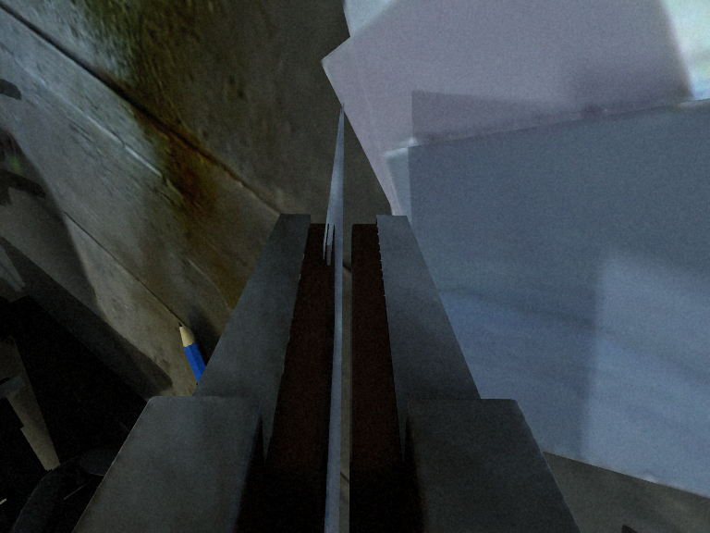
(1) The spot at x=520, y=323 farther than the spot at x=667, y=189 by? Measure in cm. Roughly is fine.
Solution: ~5cm
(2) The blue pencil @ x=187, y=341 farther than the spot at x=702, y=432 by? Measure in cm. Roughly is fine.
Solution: ~25cm
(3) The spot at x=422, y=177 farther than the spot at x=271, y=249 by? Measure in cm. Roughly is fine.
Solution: ~15cm
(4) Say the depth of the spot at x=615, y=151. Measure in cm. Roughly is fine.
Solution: ~17cm
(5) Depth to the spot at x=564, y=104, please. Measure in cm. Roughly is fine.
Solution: ~18cm
